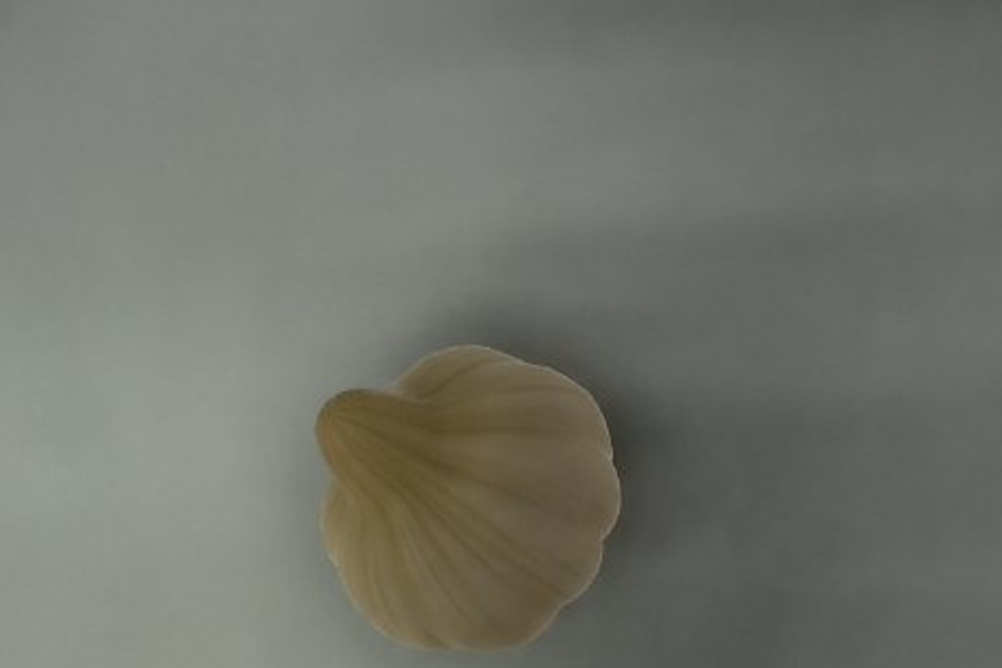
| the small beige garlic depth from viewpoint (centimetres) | 12.7 |
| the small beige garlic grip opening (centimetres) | 4.2 |
